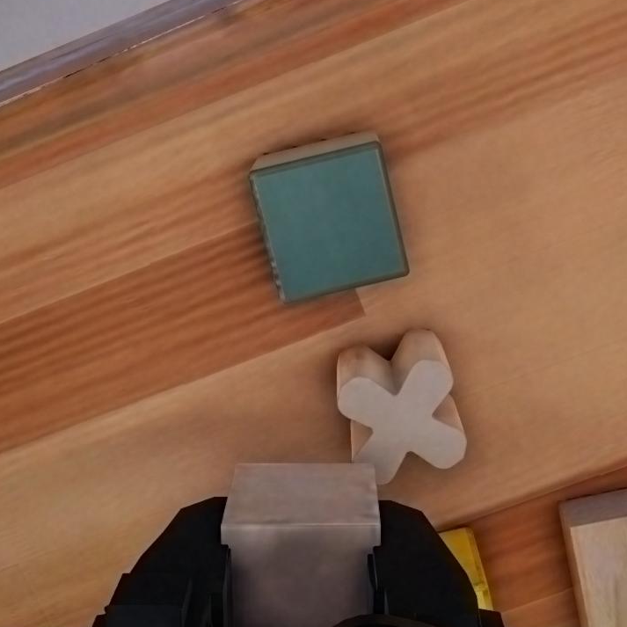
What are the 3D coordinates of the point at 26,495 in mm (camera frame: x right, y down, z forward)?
(-74, 47, 260)

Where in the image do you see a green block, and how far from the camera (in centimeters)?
[344, 184], 20.8 centimeters

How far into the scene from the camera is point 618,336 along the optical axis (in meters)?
0.246

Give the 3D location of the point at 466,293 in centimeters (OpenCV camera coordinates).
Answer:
(3.7, -0.5, 24.3)

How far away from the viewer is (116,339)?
24.8 centimetres

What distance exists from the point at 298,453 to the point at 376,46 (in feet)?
0.335

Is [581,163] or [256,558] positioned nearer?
[256,558]

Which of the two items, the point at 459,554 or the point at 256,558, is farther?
the point at 459,554

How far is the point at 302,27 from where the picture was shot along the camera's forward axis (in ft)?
0.747

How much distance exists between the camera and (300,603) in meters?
0.186

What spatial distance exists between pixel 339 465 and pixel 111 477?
0.076 m

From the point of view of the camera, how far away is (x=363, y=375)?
0.734 ft

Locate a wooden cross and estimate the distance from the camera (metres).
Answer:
(419, 408), 0.224 metres

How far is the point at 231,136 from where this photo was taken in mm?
234

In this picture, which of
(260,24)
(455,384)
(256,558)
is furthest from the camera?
(455,384)

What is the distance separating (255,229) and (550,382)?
8.2cm

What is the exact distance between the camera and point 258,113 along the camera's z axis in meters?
0.233

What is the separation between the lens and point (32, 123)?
0.235m

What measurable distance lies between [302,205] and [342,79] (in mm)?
39
